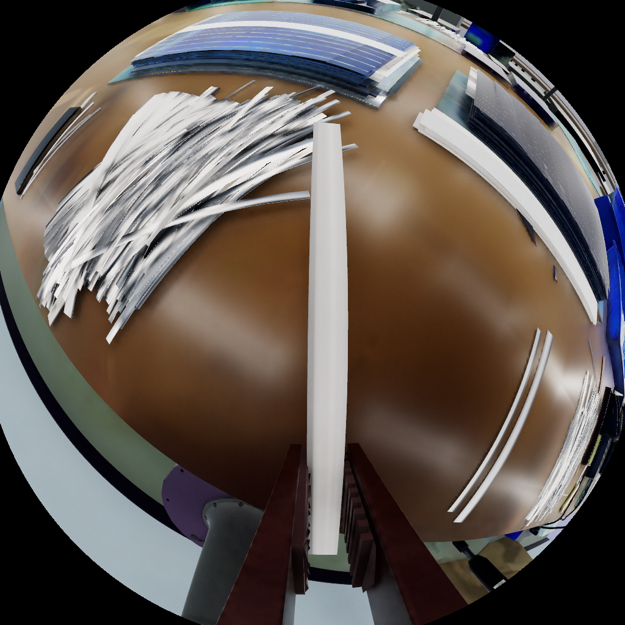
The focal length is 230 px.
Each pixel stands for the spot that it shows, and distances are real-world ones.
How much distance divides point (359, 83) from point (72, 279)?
245 millimetres

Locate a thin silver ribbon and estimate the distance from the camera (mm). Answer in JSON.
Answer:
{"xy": [149, 239], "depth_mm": 88}

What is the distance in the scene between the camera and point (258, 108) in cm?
10.2

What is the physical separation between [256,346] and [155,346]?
0.182 ft

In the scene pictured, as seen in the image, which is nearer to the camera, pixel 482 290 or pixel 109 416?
pixel 482 290

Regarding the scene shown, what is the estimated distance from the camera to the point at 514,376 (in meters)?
0.116

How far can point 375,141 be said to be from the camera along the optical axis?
12.0 cm

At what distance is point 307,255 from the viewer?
109 millimetres

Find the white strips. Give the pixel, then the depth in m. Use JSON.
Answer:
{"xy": [460, 142], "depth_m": 0.116}

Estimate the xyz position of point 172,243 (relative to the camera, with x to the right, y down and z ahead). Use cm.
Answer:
(-7.2, -3.5, 9.9)

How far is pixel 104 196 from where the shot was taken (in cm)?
9.0

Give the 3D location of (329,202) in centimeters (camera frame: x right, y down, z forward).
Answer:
(0.5, -3.3, 6.3)

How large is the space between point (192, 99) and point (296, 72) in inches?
3.45

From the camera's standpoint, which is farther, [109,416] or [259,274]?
[109,416]

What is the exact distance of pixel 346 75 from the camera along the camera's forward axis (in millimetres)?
107

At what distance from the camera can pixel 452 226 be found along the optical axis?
0.119m

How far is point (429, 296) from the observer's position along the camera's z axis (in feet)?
0.371

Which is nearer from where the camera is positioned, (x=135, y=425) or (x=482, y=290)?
(x=135, y=425)

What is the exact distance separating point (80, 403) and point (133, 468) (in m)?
0.462
